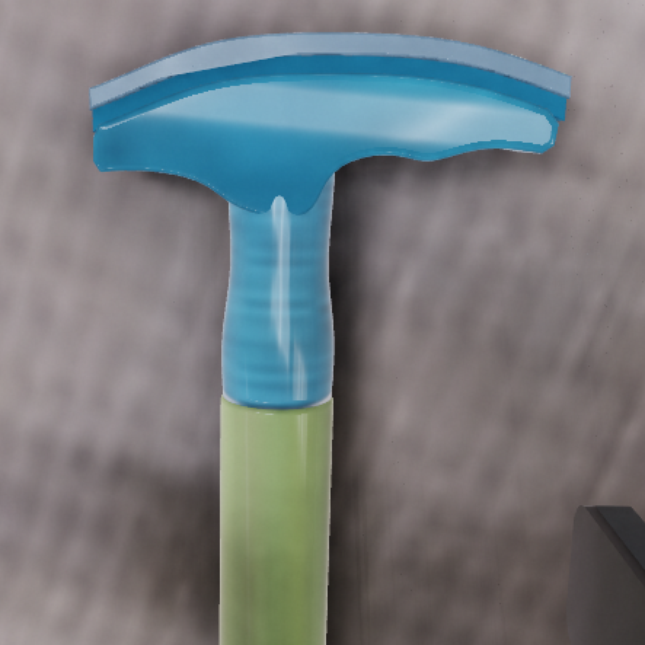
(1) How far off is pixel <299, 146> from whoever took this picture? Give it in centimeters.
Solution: ~14.6 cm
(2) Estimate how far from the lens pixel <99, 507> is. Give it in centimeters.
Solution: ~18.1 cm
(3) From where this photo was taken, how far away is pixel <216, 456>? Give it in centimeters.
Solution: ~17.9 cm
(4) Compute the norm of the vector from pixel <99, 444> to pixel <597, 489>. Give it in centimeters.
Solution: ~9.3 cm
